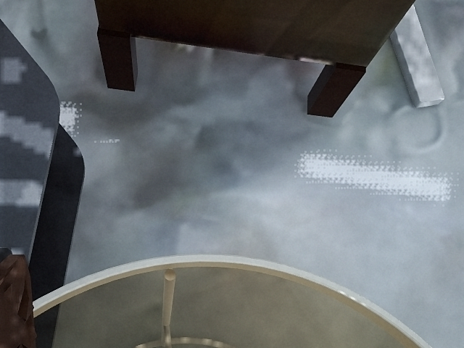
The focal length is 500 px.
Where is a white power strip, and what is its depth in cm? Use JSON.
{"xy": [420, 71], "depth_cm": 110.2}
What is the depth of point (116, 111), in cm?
100.5
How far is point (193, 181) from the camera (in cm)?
97.8
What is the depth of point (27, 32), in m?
1.03
